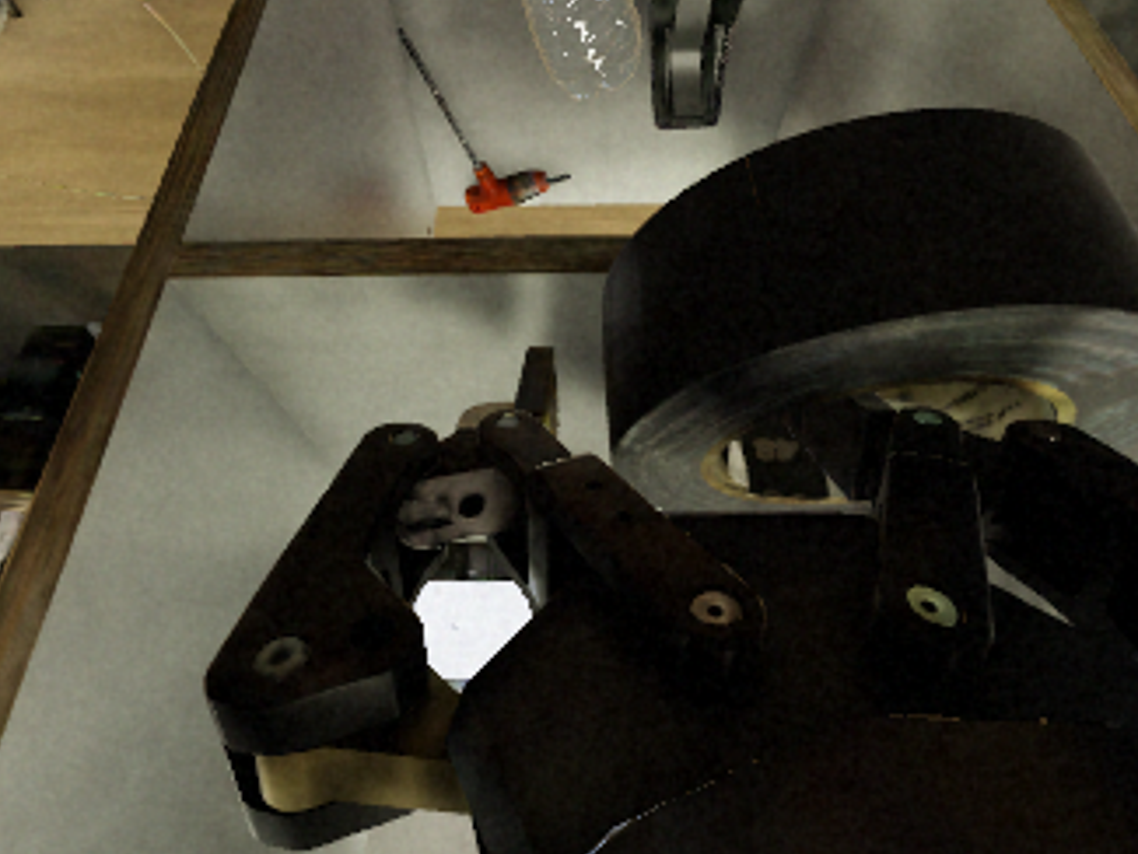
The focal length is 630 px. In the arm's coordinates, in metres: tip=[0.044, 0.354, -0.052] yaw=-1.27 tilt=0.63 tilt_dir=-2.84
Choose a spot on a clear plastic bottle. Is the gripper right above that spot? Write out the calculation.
Clear plastic bottle: pixel (597, 40)
Spot straight below the gripper: (659, 302)
Gap right in the image ≈ -0.003 m
Gap up in the image ≈ -0.079 m, ignoring height (the point only appears above the landing spot because of the viewpoint)
Image right, in the arm's axes = (cos(yaw), sin(yaw)) = (cos(-1.27), sin(-1.27)) = (0.296, -0.955)
Image up, in the arm's axes = (-sin(yaw), cos(yaw)) = (0.955, 0.296)
Move = gap right × image right + gap up × image up = -0.003 × (0.296, -0.955) + (-0.079) × (0.955, 0.296) = (-0.076, -0.021) m
New position = tip + move = (0.044, 0.354) + (-0.076, -0.021) = (-0.032, 0.333) m
Length of the move = √((-0.076)² + (-0.021)²) = 0.079 m
Lined up (within 0.02 m)? 0.079 ≥ 0.02, so no
